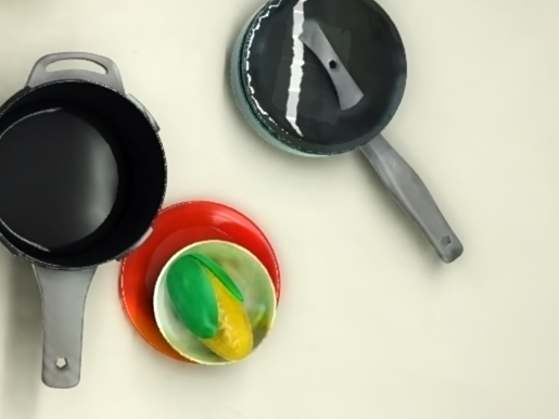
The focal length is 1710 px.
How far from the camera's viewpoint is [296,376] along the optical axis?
1.136m

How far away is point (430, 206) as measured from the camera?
3.738 feet

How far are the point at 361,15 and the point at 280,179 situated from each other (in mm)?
120

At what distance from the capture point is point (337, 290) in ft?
3.764

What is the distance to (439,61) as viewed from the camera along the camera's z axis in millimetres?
1176

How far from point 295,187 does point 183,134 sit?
8.4cm

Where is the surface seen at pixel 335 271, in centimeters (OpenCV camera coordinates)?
(3.8, 4.2, 114.8)

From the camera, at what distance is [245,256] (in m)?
1.092

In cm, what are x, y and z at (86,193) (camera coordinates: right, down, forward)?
(-12.5, -1.0, 110.0)

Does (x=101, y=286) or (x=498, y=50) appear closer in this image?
(x=101, y=286)

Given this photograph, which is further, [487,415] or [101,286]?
[487,415]

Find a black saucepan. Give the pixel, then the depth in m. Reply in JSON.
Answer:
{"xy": [55, 165], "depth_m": 1.095}

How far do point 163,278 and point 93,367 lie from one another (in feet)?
0.251

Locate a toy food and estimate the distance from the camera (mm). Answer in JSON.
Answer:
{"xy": [201, 301], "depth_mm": 1069}

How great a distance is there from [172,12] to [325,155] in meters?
0.138

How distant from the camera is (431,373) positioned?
3.816ft

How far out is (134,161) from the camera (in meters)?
1.096

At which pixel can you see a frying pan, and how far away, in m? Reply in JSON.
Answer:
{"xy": [396, 170], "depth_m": 1.134}

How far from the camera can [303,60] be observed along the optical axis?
43.53 inches
